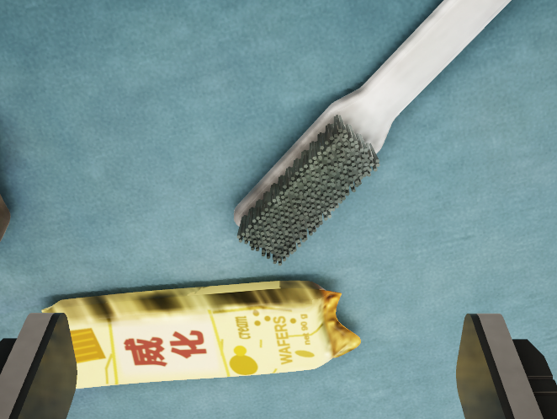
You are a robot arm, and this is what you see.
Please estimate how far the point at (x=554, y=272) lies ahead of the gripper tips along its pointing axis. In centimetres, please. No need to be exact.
about 23 centimetres

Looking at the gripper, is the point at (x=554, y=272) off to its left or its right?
right

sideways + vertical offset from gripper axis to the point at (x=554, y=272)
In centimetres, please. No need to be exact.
right 17 centimetres, then down 16 centimetres

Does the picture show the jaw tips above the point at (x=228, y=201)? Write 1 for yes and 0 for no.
0

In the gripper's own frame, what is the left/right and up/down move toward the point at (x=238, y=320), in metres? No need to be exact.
left 0.02 metres, then down 0.18 metres

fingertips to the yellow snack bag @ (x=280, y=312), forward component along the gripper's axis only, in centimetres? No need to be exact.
about 21 centimetres

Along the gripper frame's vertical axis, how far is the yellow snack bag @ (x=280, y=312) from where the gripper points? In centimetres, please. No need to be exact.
down 17 centimetres

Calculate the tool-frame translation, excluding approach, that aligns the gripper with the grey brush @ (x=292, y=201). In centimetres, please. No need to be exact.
right 1 centimetre; down 9 centimetres

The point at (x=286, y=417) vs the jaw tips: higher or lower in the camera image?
lower

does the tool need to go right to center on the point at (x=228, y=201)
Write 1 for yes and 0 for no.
0

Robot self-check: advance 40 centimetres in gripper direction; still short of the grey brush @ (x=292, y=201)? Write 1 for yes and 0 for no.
0

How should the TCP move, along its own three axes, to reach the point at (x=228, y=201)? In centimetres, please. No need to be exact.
left 3 centimetres, then down 11 centimetres, then forward 23 centimetres

